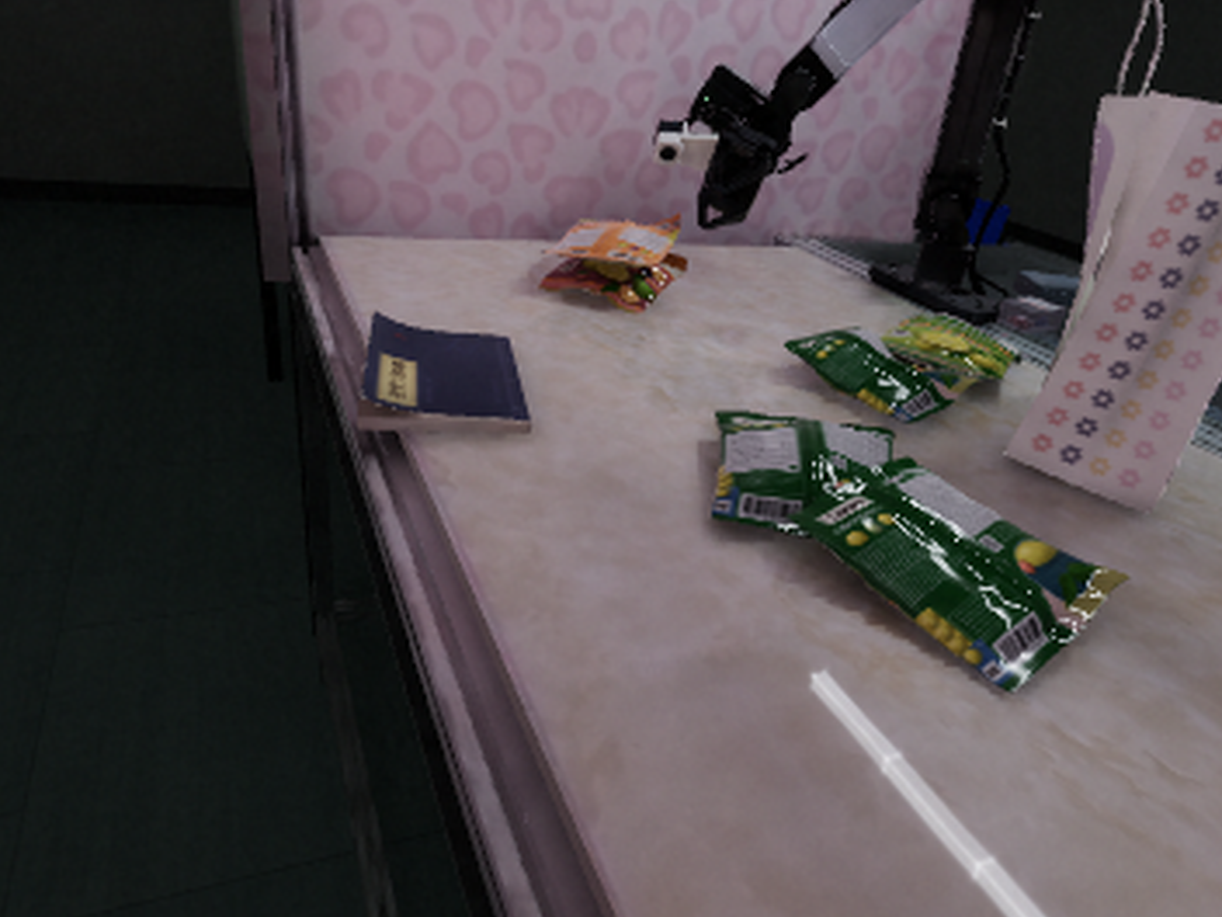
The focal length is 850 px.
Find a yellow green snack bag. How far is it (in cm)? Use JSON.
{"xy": [949, 345], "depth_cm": 86.4}
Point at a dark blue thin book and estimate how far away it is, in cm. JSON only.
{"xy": [397, 373], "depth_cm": 67.6}
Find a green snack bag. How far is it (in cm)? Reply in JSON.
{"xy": [862, 366], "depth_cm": 78.7}
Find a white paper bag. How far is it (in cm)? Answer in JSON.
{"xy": [1171, 234], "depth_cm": 60.1}
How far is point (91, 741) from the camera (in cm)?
129.3
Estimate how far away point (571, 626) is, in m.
0.453
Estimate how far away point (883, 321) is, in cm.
102.1
